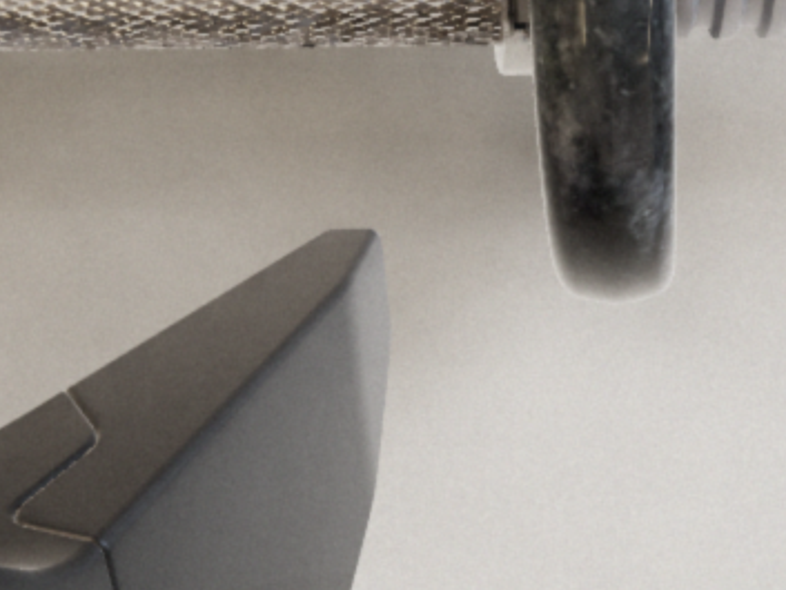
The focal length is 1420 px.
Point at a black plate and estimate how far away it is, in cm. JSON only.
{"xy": [626, 194], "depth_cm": 15.5}
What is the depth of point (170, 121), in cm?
22.5
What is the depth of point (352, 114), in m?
0.228
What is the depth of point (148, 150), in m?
0.225
